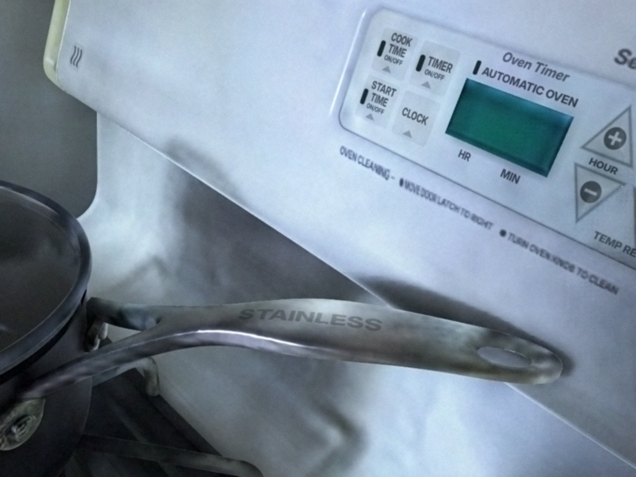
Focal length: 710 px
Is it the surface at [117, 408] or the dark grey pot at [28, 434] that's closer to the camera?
dark grey pot at [28, 434]
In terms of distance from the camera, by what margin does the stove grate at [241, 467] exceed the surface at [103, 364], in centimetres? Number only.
8.1
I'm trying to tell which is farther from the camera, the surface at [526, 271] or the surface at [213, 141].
surface at [213, 141]
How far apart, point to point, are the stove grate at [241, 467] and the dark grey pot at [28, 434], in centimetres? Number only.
11.0
